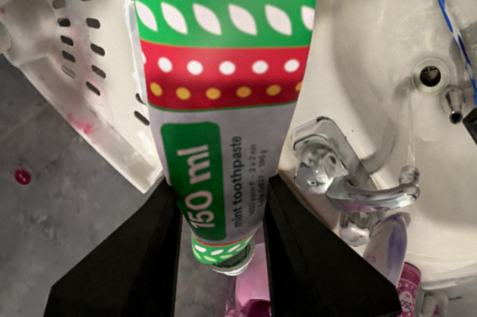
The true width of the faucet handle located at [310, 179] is 4 cm.
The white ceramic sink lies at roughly 37 cm from the camera.
